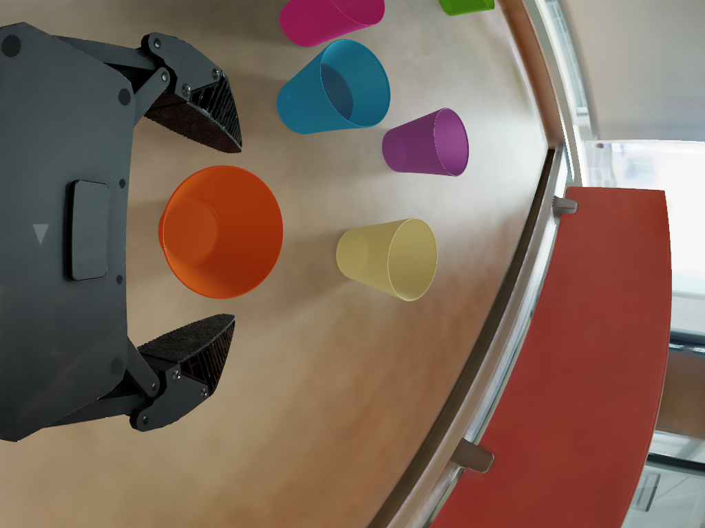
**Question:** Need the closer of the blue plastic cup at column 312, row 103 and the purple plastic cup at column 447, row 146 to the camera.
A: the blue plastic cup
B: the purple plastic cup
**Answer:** A

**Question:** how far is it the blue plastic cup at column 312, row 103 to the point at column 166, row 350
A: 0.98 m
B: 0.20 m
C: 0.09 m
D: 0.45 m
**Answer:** B

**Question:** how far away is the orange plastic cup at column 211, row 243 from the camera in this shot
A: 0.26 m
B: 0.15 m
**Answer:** A

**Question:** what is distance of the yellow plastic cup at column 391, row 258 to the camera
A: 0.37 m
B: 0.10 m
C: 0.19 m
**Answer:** A

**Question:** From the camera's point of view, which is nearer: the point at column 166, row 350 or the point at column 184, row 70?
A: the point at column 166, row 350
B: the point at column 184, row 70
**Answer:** B

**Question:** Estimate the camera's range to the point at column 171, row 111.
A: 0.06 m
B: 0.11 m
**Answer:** B

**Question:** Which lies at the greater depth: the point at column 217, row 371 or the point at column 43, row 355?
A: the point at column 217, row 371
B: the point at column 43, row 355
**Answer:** A

